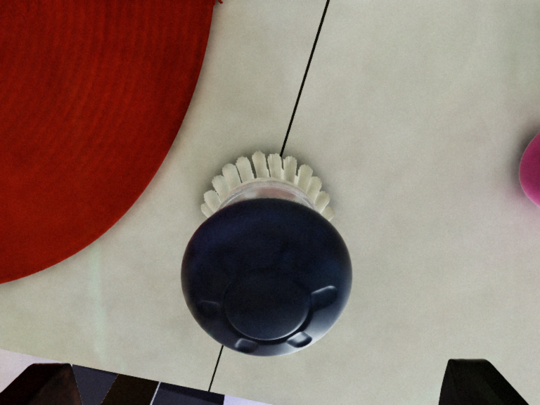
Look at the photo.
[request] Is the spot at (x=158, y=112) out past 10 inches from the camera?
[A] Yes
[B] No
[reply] B
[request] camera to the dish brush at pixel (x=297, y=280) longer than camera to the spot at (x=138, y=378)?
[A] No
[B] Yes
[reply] A
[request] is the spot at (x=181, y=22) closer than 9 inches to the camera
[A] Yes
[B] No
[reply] A
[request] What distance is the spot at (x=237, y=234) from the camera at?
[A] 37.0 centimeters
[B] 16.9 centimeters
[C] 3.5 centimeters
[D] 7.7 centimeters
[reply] D
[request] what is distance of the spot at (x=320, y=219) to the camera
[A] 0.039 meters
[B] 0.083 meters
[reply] B
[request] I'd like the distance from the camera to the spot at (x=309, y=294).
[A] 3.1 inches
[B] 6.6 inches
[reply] A
